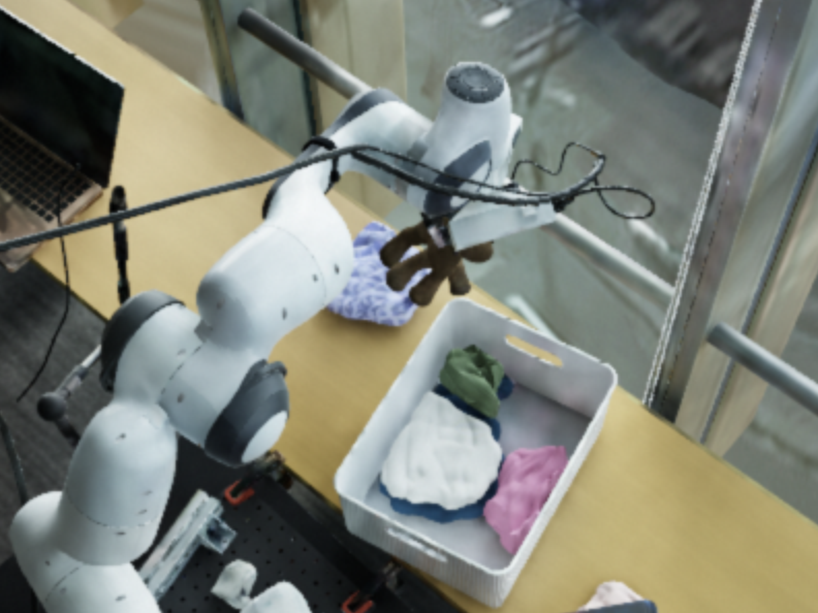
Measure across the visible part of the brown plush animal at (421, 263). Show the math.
Real size ≈ 13.9 cm
Edges: (380, 249), (468, 279)
Size in pixels = √((468 − 380)² + (279 − 249)²) = 93 px
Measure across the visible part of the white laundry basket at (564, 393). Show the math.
Real size ≈ 40.4 cm
Edges: (406, 561), (537, 330)
Size in pixels = √((537 − 406)² + (561 − 330)²) = 266 px
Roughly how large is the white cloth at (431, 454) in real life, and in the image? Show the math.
Real size ≈ 16.4 cm
Edges: (399, 434), (487, 490)
Size in pixels = √((487 − 399)² + (490 − 434)²) = 104 px
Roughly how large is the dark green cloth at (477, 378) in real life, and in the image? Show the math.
Real size ≈ 9.5 cm
Edges: (446, 357), (497, 392)
Size in pixels = √((497 − 446)² + (392 − 357)²) = 62 px
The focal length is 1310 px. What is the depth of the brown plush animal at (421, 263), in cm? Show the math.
Distance from the camera = focal length × real size / size in pixels = 1310 × 13.9 / 93 = 195.8 cm
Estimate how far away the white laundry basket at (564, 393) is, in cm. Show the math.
Distance from the camera = focal length × real size / size in pixels = 1310 × 40.4 / 266 = 199.0 cm
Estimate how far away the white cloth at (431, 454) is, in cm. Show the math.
Distance from the camera = focal length × real size / size in pixels = 1310 × 16.4 / 104 = 206.6 cm
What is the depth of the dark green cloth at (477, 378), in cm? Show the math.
Distance from the camera = focal length × real size / size in pixels = 1310 × 9.5 / 62 = 200.7 cm
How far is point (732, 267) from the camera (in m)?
1.807
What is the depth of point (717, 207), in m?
1.692
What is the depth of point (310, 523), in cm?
200.7
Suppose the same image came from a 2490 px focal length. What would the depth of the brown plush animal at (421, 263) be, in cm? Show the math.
Distance from the camera = focal length × real size / size in pixels = 2490 × 13.9 / 93 = 372.2 cm
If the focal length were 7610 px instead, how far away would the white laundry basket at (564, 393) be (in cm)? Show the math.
Distance from the camera = focal length × real size / size in pixels = 7610 × 40.4 / 266 = 1155.8 cm
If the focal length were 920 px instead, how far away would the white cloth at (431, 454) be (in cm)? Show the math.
Distance from the camera = focal length × real size / size in pixels = 920 × 16.4 / 104 = 145.1 cm
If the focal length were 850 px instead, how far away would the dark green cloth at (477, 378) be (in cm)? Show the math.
Distance from the camera = focal length × real size / size in pixels = 850 × 9.5 / 62 = 130.2 cm
